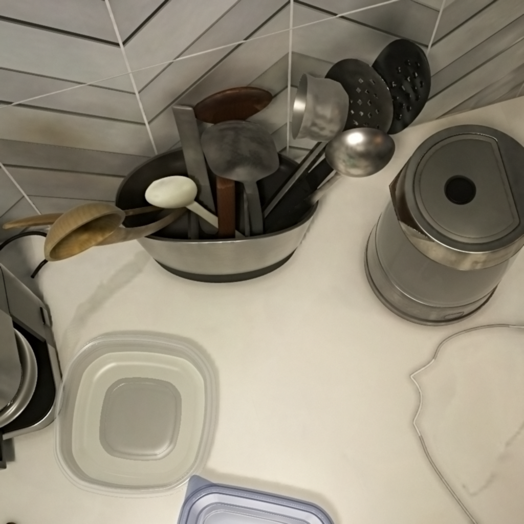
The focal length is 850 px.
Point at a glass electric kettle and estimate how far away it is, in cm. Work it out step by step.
Pixel: (454, 228)
Opposite edges: (388, 197), (522, 248)
Span in the image = √((522 − 388)² + (248 − 197)²) = 143 px
True span ≈ 13.3 cm
Distance from the camera = focal length × true span ÷ span in the image = 850 × 13.3 ÷ 143 = 79.1 cm
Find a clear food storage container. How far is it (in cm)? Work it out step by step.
Pixel: (157, 399)
Opposite edges: (127, 498), (142, 334)
Span in the image = √((142 − 127)² + (498 − 334)²) = 165 px
True span ≈ 17.3 cm
Distance from the camera = focal length × true span ÷ span in the image = 850 × 17.3 ÷ 165 = 89.1 cm
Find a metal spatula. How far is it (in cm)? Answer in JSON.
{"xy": [236, 148], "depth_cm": 86.1}
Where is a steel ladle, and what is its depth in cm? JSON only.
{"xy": [370, 158], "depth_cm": 78.9}
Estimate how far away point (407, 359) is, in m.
0.97
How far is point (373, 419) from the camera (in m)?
0.95
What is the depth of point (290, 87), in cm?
86.9
